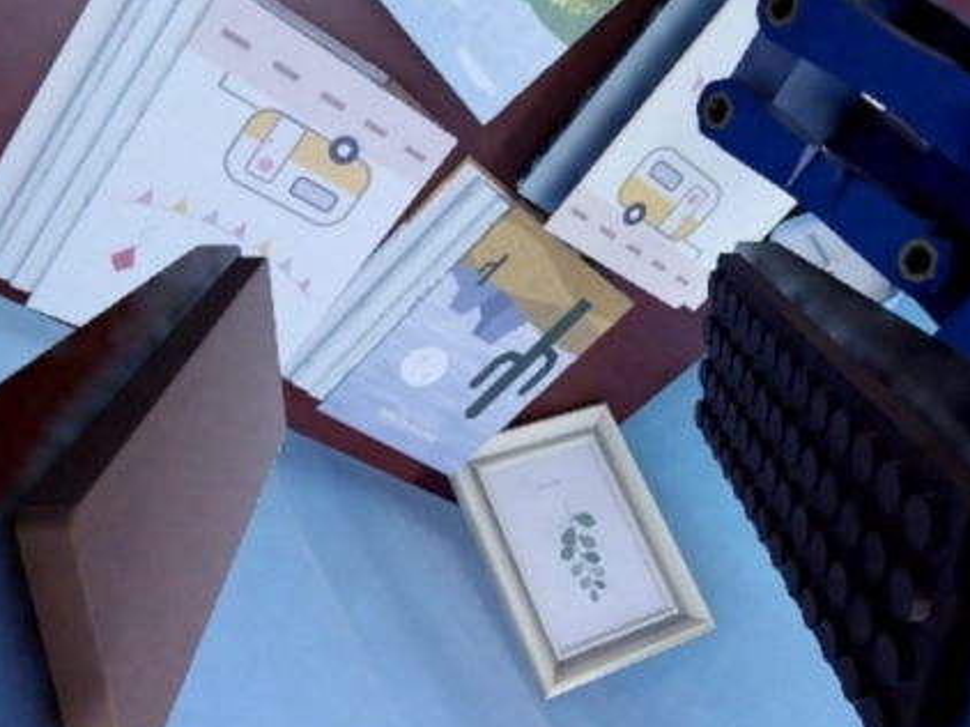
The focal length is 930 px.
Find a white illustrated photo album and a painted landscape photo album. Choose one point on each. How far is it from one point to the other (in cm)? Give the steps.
White illustrated photo album: pixel (139, 175), depth ≈ 41.0 cm
Painted landscape photo album: pixel (405, 330), depth ≈ 56.2 cm
Gap across the image ≈ 11.4 cm
Depth gap = 56.2 - 41.0 = 15.2 cm
Straight-line distance = sqrt(gap across the image^2 + depth gap^2) = sqrt(11.4^2 + 15.2^2) = 19.0 cm
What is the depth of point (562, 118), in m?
0.524
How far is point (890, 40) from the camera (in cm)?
12.6
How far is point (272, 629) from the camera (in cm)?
44.3
